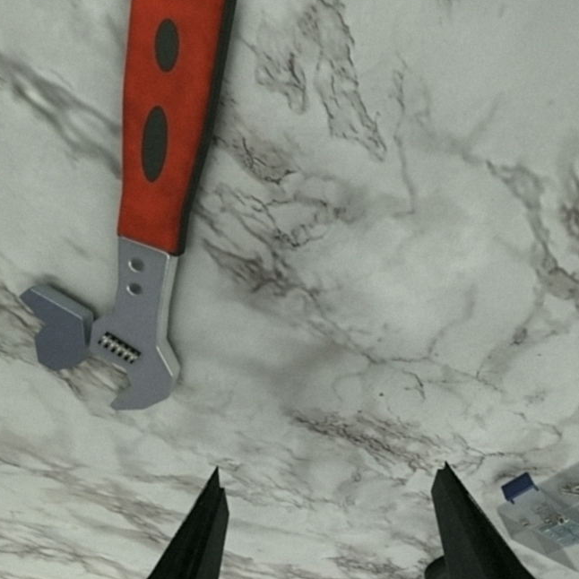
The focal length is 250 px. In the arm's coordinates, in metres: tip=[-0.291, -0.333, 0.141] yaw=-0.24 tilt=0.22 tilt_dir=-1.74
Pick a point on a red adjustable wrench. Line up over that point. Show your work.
Red adjustable wrench: at (193, 52)
Going straight down, the gripper lands at: (324, 339)
Gap right in the image ≈ -0.049 m
Gap up in the image ≈ 0.138 m
Image right, in the arm's axes = (cos(yaw), sin(yaw)) = (cos(-0.24), sin(-0.24)) = (0.971, -0.238)
Image up, in the arm's axes = (-sin(yaw), cos(yaw)) = (0.238, 0.971)
Move = gap right × image right + gap up × image up = -0.049 × (0.971, -0.238) + 0.138 × (0.238, 0.971) = (-0.015, 0.146) m
Target = tip + move = (-0.291, -0.333) + (-0.015, 0.146) = (-0.306, -0.187) m
Distance to move = √((-0.015)² + 0.146²) = 0.147 m
Lined up to begin with (within 0.02 m)? 0.147 ≥ 0.02, so no
